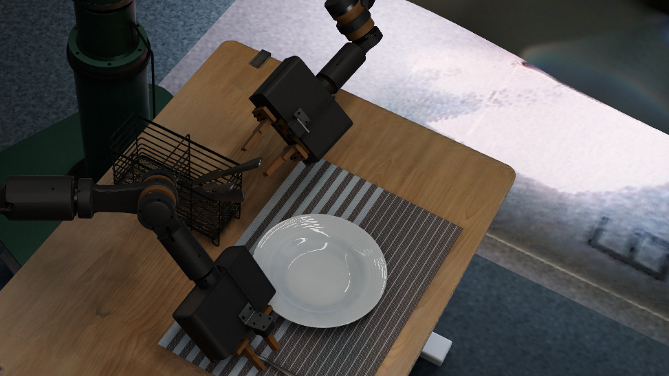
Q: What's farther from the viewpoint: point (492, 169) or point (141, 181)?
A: Point (492, 169)
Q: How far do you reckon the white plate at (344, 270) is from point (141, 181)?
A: Roughly 0.37 meters
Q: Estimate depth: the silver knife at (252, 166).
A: Roughly 1.57 meters
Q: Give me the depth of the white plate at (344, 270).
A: Roughly 1.70 meters
